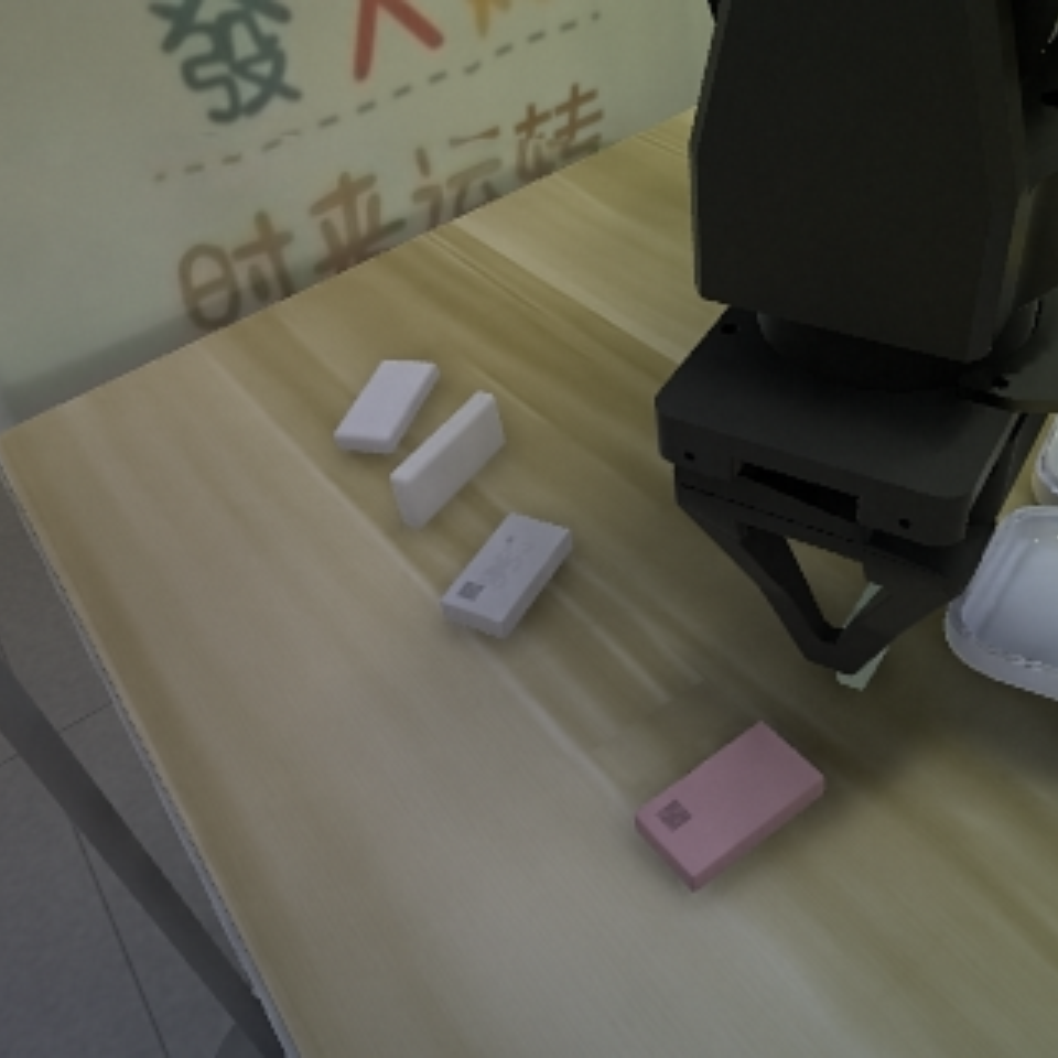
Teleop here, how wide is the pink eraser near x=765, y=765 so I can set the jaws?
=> 2.4 cm
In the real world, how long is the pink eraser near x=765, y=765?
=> 4.5 cm
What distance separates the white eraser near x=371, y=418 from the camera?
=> 42.2 cm
